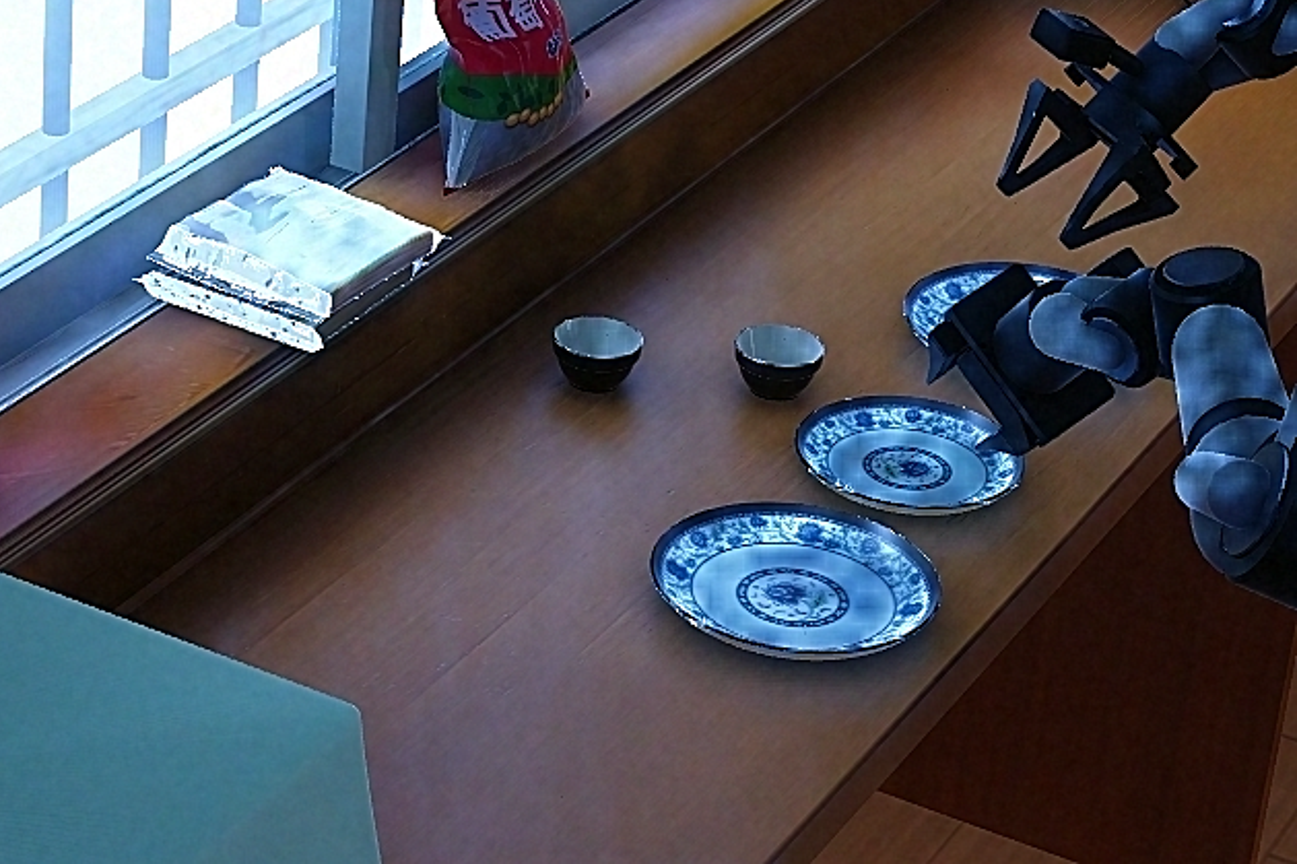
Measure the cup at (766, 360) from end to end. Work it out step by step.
Actual span ≈ 5.8 cm
Endpoints: (734, 354), (818, 370)
Span in the image = √((818 - 734)² + (370 - 354)²) = 86 px
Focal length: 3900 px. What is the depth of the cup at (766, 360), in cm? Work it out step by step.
Distance from the camera = focal length × actual span / span in the image = 3900 × 5.8 / 86 = 263.0 cm
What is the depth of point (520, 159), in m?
2.716
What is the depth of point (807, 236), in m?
2.860
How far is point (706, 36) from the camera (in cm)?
294.1
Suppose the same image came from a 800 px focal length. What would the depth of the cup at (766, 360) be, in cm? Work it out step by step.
Distance from the camera = focal length × actual span / span in the image = 800 × 5.8 / 86 = 54.0 cm
